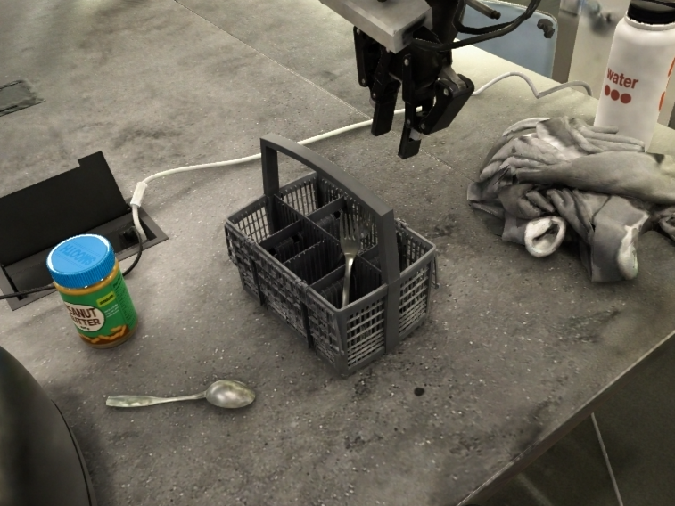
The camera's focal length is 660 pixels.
Find the depth of the black power cord @ 132,235.
Answer: 99 centimeters
Find the depth of the metal spoon @ 226,390.
Answer: 73 centimeters
Find the depth of point 372,163.
Answer: 109 centimeters
